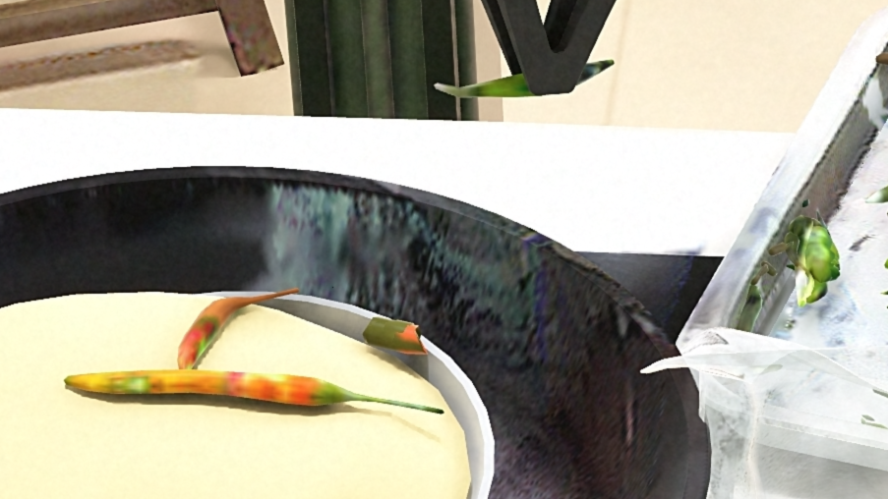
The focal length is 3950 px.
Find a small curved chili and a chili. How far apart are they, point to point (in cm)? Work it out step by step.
Small curved chili: at (221, 312), depth ≈ 124.0 cm
Chili: at (410, 337), depth ≈ 123.4 cm
Offset in the image plane ≈ 6.0 cm
Depth offset = 124.0 - 123.4 = 0.6 cm
Straight-line distance = sqrt(offset in the image plane^2 + depth offset^2) = sqrt(6.0^2 + 0.6^2) = 6.0 cm
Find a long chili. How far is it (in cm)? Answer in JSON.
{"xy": [256, 382], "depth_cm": 119.9}
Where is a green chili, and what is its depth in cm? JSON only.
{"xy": [505, 87], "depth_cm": 127.9}
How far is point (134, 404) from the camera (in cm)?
120.2
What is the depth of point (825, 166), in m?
1.51
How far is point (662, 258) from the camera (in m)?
1.49
